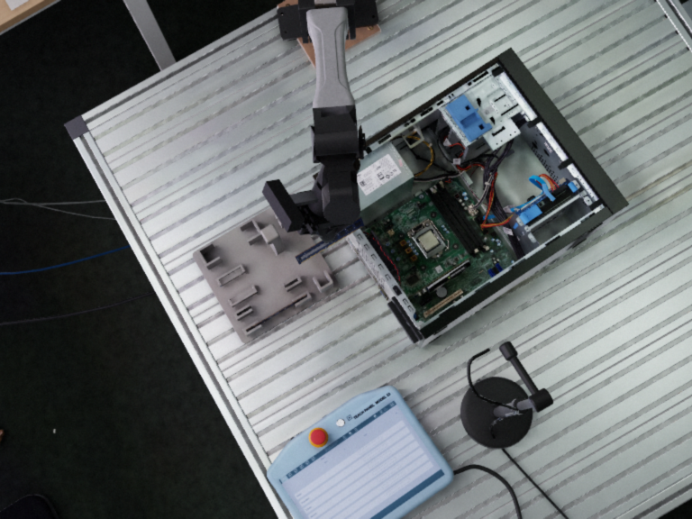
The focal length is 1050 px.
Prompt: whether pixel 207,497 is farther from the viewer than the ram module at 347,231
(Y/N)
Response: Y

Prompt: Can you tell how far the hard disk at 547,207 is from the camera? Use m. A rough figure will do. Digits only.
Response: 1.9

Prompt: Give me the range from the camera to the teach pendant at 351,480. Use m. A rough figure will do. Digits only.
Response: 1.9

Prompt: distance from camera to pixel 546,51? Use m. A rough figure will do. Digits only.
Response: 2.1

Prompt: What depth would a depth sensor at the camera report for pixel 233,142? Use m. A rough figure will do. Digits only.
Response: 2.1

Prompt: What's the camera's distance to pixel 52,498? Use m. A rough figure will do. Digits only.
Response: 2.8

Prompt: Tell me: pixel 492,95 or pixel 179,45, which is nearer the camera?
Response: pixel 492,95

